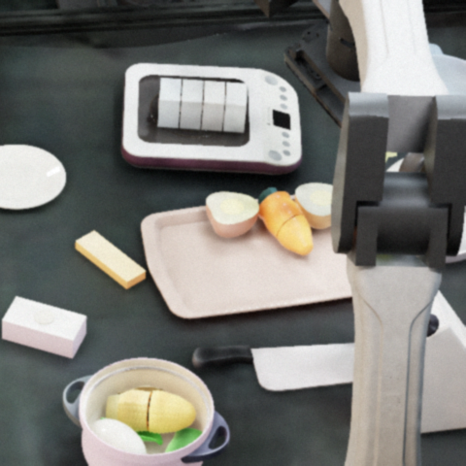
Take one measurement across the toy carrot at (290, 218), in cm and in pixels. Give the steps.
Real size: about 3.5 cm
Edges: (272, 233), (300, 210)
Apparent size = sqrt((300 - 272)^2 + (233 - 210)^2) = 36 px
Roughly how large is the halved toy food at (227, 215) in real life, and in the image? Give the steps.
Real size: about 5.0 cm
Edges: (207, 215), (257, 215)
Apparent size = 257 - 207 = 50 px
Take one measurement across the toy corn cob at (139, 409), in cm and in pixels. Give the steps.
Real size: about 7.1 cm
Edges: (108, 396), (183, 428)
Apparent size = sqrt((183 - 108)^2 + (428 - 396)^2) = 82 px
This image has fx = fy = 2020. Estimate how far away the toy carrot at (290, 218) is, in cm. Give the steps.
Depth = focal length * real size / apparent size = 2020 * 3.5 / 36 = 196.4 cm
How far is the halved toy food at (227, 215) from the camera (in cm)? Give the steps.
Depth = focal length * real size / apparent size = 2020 * 5.0 / 50 = 202.0 cm
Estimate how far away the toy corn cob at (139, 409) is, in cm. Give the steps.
Depth = focal length * real size / apparent size = 2020 * 7.1 / 82 = 174.9 cm
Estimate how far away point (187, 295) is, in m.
1.904
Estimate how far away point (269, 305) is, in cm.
188.5
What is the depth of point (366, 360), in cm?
148.6
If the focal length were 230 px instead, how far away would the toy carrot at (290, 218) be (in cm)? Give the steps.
Depth = focal length * real size / apparent size = 230 * 3.5 / 36 = 22.4 cm
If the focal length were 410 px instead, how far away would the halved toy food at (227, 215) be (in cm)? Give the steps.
Depth = focal length * real size / apparent size = 410 * 5.0 / 50 = 41.0 cm
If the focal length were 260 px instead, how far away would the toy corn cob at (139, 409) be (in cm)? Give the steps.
Depth = focal length * real size / apparent size = 260 * 7.1 / 82 = 22.5 cm
